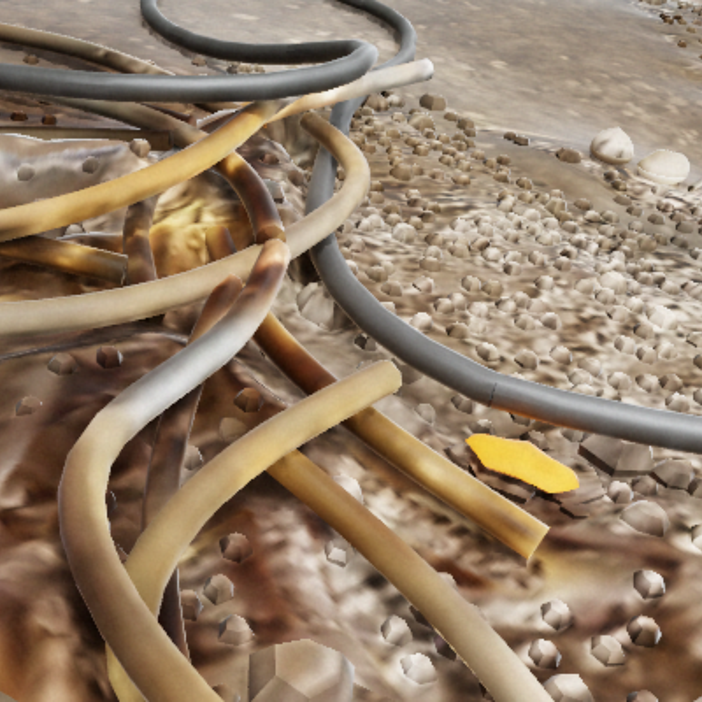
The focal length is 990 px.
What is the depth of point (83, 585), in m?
0.141
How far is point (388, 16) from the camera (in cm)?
52.5
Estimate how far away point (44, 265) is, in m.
0.243
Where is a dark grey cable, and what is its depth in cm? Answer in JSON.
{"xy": [204, 88], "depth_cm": 27.5}
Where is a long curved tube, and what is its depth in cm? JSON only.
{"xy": [95, 553], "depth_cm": 14.3}
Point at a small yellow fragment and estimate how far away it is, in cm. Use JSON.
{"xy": [497, 455], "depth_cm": 21.2}
